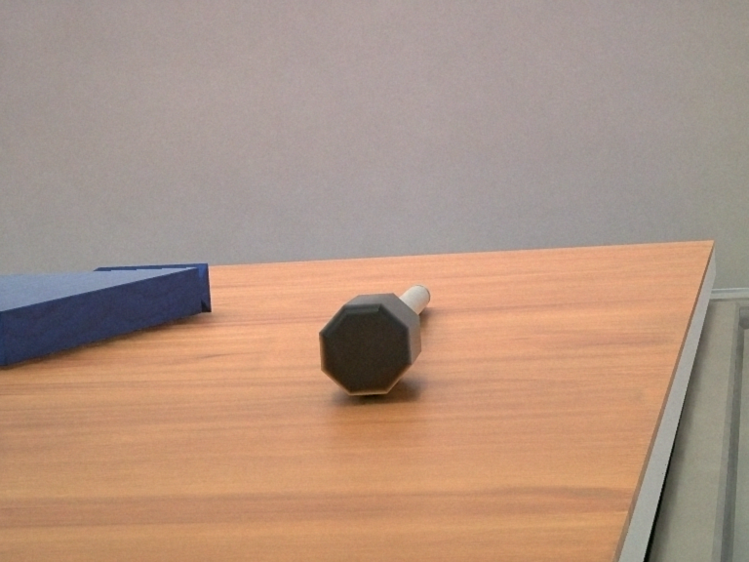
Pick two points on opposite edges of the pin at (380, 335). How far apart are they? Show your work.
Real size ≈ 1.6 cm
Edge pixels: (345, 303), (412, 363)
Apparent size = √((412 - 345)² + (363 - 303)²) = 90 px
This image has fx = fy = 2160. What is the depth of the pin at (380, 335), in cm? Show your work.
Depth = focal length · real size / apparent size = 2160 · 1.6 / 90 = 38.4 cm
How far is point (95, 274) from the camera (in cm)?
56.0
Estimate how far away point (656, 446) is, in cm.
33.4
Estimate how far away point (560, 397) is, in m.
0.371
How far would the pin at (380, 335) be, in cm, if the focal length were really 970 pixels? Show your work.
Depth = focal length · real size / apparent size = 970 · 1.6 / 90 = 17.2 cm
